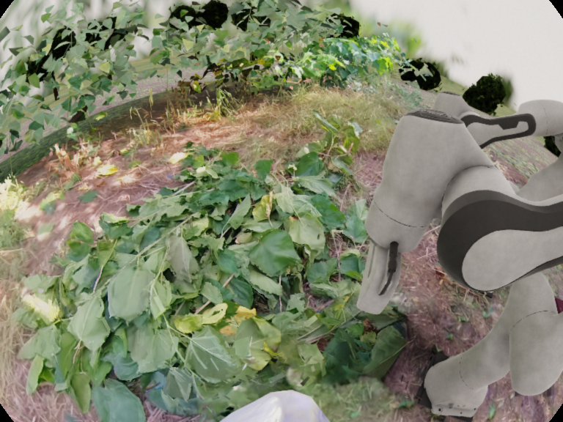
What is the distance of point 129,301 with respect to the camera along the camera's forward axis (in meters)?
0.456

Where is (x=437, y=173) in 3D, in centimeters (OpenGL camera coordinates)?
(16.3, 4.0, -20.7)

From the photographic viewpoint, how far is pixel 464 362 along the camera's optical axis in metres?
0.330

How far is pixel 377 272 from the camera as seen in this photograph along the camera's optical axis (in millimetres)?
257

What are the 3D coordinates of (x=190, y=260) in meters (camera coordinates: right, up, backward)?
(-0.257, -0.140, -0.619)

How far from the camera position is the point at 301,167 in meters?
1.232

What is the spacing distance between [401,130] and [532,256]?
0.601 feet

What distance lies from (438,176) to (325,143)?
1.193 m

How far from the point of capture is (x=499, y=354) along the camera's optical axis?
25.9 centimetres

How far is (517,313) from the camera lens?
240mm

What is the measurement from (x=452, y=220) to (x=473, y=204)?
0.023 m

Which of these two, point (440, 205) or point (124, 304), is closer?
point (440, 205)

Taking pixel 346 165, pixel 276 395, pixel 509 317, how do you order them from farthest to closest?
1. pixel 346 165
2. pixel 509 317
3. pixel 276 395

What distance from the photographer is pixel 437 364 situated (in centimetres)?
45.0

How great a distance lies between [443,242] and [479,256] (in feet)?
0.127

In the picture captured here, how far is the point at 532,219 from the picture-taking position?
10.7cm

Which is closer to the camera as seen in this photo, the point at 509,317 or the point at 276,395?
the point at 276,395
